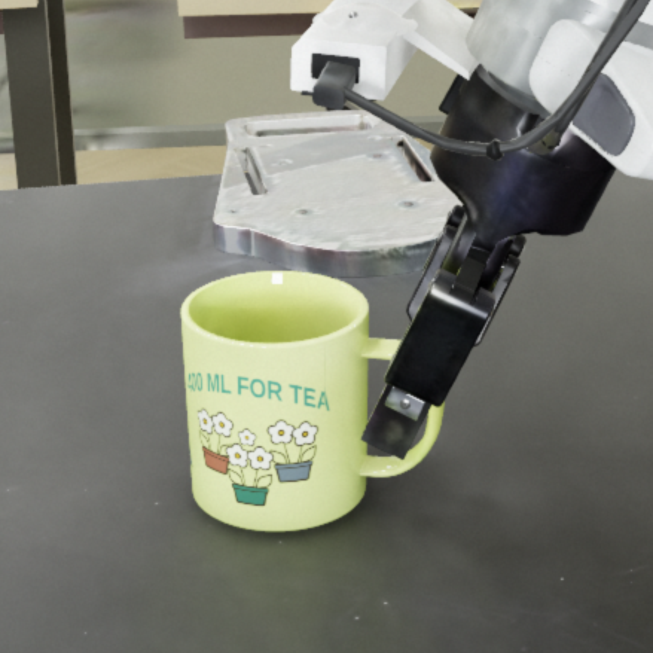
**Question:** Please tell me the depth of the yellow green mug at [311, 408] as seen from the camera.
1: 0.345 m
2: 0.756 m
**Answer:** 2

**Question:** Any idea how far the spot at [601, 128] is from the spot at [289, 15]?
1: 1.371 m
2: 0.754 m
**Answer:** 1

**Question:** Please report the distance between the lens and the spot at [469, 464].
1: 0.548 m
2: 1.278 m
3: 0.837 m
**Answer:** 3

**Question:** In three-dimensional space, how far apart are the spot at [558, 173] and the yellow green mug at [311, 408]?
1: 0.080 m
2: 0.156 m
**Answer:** 2

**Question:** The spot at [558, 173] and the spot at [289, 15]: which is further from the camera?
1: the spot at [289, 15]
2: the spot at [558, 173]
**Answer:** 1

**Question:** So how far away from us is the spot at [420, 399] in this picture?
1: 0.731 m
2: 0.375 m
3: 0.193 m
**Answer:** 1

